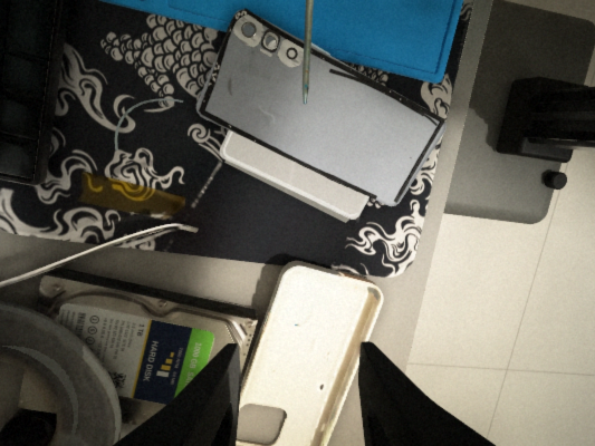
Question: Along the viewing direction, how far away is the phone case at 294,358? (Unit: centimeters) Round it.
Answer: About 33 cm.

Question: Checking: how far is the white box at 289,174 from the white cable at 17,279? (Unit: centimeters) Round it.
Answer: About 19 cm.

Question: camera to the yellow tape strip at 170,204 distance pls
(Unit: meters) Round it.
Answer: About 0.29 m.

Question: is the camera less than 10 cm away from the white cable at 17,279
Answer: No.

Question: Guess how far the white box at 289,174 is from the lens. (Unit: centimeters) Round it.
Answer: About 29 cm.

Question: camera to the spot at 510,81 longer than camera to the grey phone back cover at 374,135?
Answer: Yes.

